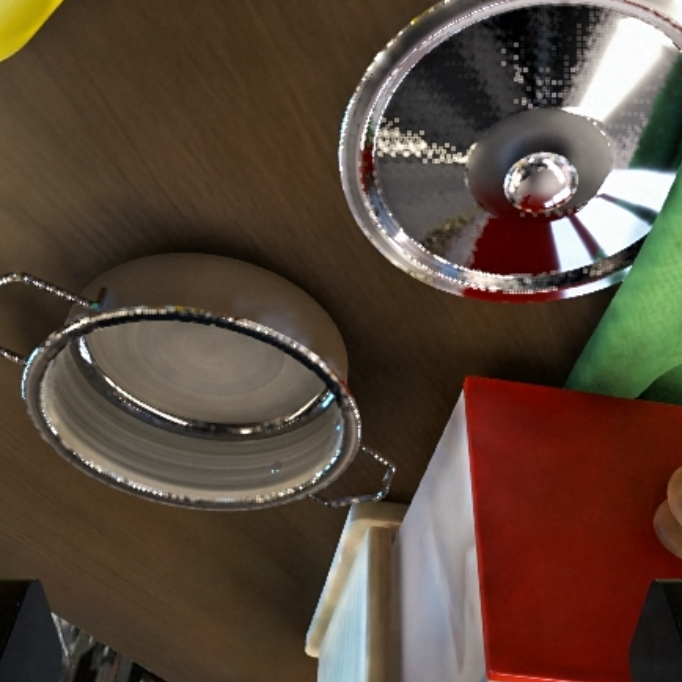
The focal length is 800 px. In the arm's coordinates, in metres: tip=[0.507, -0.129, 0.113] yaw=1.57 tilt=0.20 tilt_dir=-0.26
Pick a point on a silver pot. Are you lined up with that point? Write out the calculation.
Silver pot: at (234, 403)
Where the gripper would land: (368, 155)
Gap right in the image ≈ -0.044 m
Gap up in the image ≈ -0.107 m
Image right, in the arm's axes = (cos(yaw), sin(yaw)) = (cos(1.57), sin(1.57)) = (0.001, 1.000)
Image up, in the arm's axes = (-sin(yaw), cos(yaw)) = (-1.000, 0.001)
Move = gap right × image right + gap up × image up = -0.044 × (0.001, 1.000) + (-0.107) × (-1.000, 0.001) = (0.107, -0.044) m
Goal = tip + move = (0.507, -0.129) + (0.107, -0.044) = (0.614, -0.173) m
Length of the move = √(0.107² + (-0.044)²) = 0.116 m
Lined up (within 0.02 m)? 0.116 ≥ 0.02, so no
